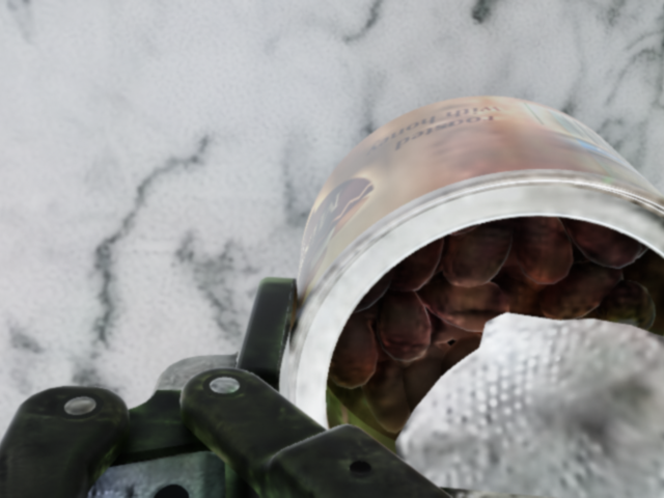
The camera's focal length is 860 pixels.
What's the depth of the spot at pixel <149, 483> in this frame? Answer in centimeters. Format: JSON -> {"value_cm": 11.4}
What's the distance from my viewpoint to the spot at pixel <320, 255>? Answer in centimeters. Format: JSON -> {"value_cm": 15.7}
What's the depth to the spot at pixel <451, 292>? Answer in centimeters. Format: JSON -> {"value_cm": 17.8}
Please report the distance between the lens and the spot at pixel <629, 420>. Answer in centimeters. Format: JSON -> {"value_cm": 16.9}
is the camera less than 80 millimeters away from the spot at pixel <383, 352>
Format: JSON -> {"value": false}
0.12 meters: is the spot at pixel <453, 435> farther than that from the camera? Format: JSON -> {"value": true}
